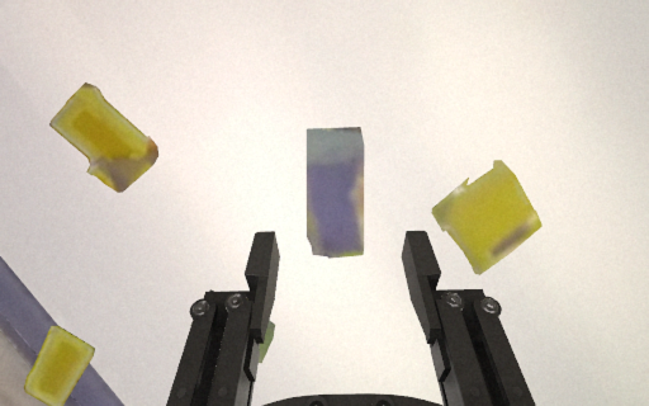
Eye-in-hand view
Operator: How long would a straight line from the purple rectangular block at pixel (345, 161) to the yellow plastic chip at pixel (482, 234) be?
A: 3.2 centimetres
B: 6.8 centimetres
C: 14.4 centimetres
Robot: B
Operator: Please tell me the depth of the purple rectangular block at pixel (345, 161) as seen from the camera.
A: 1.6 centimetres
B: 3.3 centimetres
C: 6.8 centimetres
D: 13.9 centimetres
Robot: D
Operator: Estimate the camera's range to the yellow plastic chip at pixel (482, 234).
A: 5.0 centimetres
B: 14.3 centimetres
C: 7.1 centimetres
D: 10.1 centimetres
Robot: B
